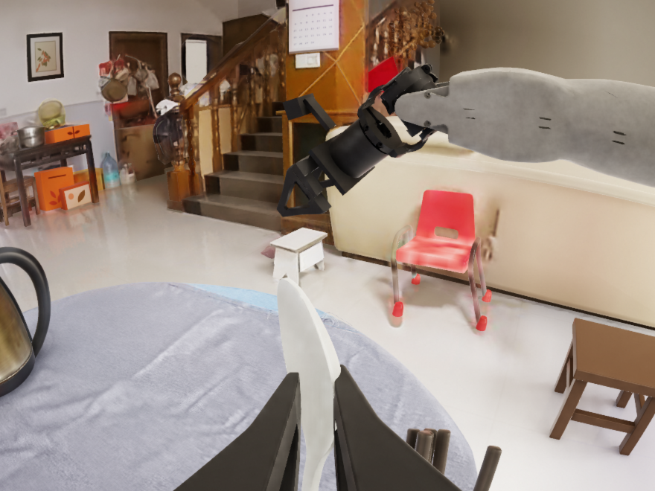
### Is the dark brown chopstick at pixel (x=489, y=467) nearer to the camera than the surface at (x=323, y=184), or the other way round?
dark brown chopstick at pixel (x=489, y=467)

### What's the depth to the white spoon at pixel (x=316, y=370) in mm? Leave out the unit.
115

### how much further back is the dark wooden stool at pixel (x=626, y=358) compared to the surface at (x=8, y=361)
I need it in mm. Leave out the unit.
508

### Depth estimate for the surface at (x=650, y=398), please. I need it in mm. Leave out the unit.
810

